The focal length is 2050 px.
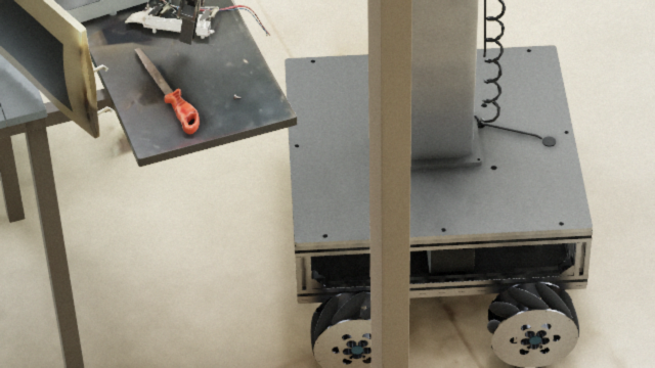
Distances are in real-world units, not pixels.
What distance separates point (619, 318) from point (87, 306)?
110.7 centimetres

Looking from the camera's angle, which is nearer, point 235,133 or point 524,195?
point 235,133

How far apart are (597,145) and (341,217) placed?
838 mm

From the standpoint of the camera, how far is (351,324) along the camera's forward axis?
4.007 metres

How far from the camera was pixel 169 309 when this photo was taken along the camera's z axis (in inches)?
168.29

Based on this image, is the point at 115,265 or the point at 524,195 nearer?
the point at 524,195

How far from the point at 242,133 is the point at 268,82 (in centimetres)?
13.4

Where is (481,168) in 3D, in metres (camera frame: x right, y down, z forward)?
(0.309, -0.032, 4.109)

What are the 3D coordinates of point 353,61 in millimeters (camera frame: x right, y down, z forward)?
(55, -260, 4351)

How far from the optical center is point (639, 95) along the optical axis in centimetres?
472.2

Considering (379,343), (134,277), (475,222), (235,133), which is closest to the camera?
(379,343)

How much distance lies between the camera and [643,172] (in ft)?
14.892

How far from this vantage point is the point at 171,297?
169.19 inches

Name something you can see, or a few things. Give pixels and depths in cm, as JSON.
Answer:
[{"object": "door switch assembly", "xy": [149, 16], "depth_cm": 367.7}]

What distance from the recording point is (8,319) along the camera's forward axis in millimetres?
4264

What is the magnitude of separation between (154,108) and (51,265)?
45.3 centimetres

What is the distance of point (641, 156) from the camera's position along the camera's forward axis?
180.11 inches

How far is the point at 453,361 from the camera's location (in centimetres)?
415.5
